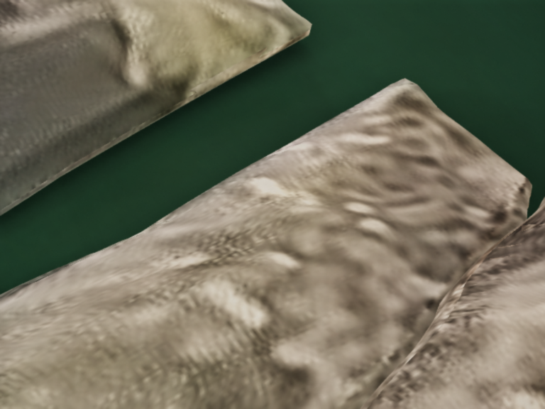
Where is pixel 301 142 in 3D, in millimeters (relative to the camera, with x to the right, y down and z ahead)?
(8, -17, 413)

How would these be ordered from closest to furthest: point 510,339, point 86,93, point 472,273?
point 510,339 → point 472,273 → point 86,93

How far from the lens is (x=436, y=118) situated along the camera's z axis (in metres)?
0.422

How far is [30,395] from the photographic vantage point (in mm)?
340

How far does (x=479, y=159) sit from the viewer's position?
0.413 m

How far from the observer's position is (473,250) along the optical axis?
378 mm

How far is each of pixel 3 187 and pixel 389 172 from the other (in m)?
0.106

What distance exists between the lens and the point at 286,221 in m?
0.373

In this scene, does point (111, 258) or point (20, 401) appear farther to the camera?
point (111, 258)

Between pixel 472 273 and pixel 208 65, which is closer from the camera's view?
pixel 472 273

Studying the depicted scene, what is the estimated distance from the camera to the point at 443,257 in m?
0.372

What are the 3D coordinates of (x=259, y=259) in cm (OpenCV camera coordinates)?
(-0.3, 1.3, 35.9)

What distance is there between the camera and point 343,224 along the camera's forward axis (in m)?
0.373

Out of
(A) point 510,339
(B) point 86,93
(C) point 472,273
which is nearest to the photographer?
(A) point 510,339

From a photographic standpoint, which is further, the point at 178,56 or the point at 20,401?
the point at 178,56

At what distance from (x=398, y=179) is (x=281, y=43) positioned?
77mm

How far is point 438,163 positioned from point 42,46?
0.122 m

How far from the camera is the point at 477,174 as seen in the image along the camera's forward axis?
0.409 meters

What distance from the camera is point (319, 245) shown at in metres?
0.368

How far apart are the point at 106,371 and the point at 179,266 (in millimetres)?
36

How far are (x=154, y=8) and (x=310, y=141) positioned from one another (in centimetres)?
7.3

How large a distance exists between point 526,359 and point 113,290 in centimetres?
10.2

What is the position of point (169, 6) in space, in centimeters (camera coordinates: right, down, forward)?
(-3.1, -6.0, 44.9)
